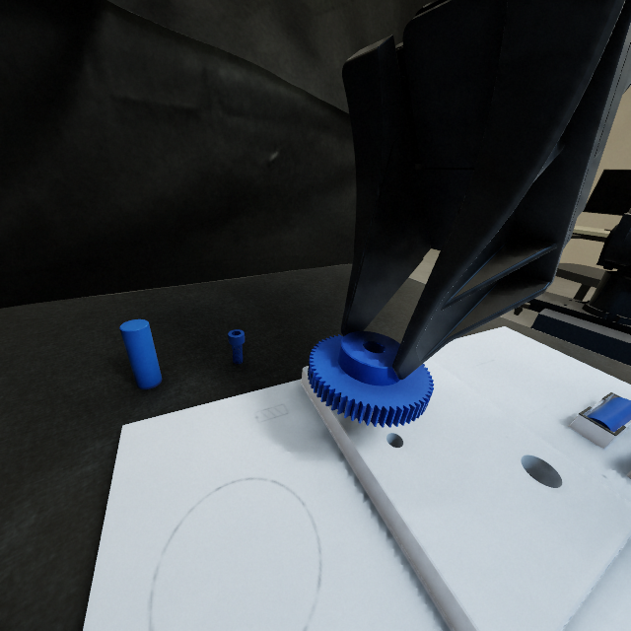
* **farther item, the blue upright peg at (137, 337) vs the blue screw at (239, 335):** blue screw
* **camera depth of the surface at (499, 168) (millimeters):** 76
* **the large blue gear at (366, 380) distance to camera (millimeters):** 116
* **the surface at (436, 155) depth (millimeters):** 113
